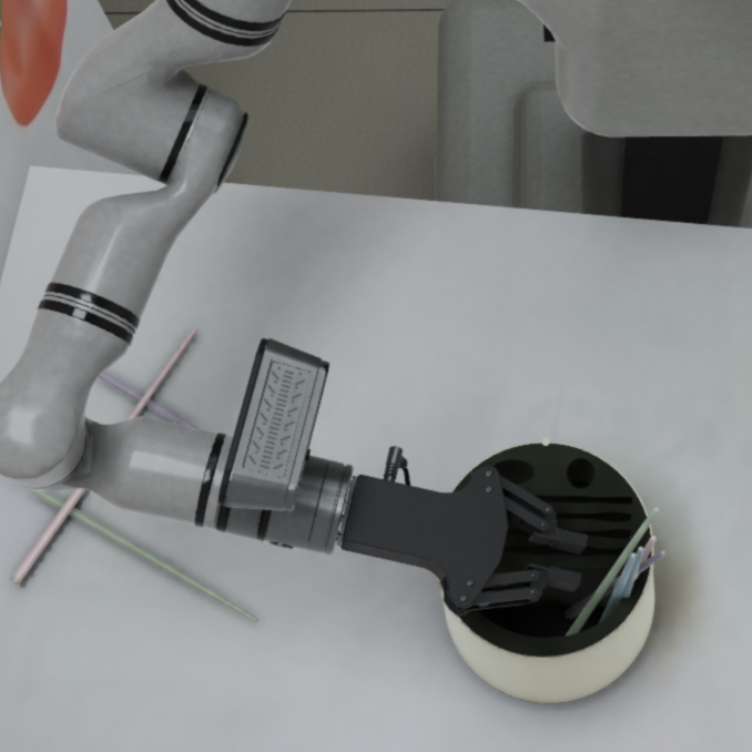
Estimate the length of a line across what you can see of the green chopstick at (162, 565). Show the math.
Real size ≈ 17.2 cm
Endpoints: (71, 510), (256, 622)
Size in pixels = sqrt((256 - 71)^2 + (622 - 510)^2) = 216 px
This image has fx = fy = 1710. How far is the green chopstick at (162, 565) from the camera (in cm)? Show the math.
Depth = focal length * real size / size in pixels = 1710 * 17.2 / 216 = 136.2 cm
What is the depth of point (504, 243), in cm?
141.2
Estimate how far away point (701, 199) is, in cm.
170.6
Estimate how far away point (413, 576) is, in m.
1.320
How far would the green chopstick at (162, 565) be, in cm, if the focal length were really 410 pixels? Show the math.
Depth = focal length * real size / size in pixels = 410 * 17.2 / 216 = 32.6 cm
